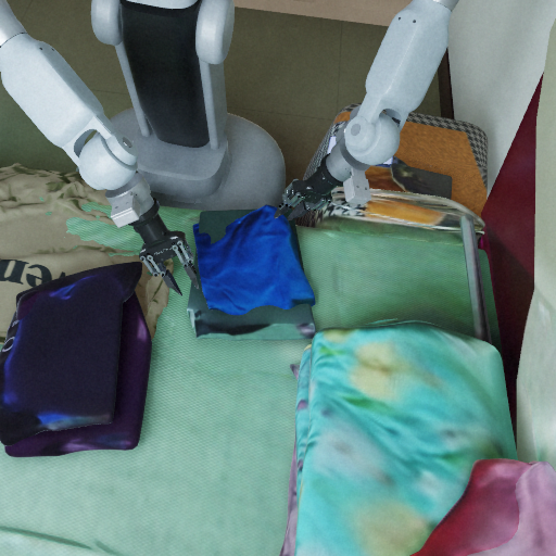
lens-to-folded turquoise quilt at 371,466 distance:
1.12 m
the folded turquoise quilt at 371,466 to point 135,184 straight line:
0.62 m
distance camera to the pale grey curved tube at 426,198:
1.65 m
